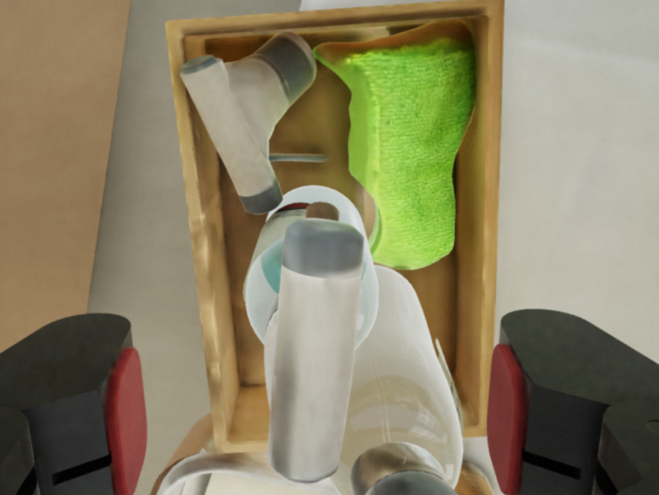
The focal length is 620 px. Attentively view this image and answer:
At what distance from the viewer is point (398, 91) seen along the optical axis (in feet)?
0.963

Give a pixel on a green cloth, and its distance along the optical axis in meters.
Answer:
(406,95), 0.295 meters

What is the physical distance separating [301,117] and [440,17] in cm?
10.2

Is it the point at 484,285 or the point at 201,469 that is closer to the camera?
the point at 484,285

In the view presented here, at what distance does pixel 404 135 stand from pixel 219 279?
0.130 meters

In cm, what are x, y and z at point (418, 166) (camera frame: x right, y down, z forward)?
(4.5, -4.1, 31.1)

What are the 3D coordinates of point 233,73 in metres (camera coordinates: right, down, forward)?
(-0.045, -0.082, 0.289)

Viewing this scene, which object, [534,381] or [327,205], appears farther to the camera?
[327,205]

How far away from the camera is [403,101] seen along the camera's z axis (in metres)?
0.295

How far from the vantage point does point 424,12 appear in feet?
0.920

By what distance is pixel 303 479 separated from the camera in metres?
0.185

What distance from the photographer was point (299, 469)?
18.4 cm

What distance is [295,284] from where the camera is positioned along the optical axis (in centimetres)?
16.6

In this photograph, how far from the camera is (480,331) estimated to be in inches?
12.98

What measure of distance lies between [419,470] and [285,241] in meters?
0.100

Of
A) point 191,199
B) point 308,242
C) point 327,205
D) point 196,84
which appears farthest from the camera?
point 191,199

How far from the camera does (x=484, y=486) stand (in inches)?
15.85

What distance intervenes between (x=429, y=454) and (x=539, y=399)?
9.9cm
